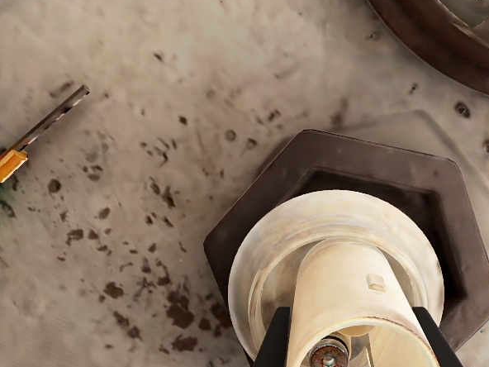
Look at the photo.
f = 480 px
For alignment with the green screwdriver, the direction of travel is left.
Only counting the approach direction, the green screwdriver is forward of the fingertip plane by 89 millimeters.
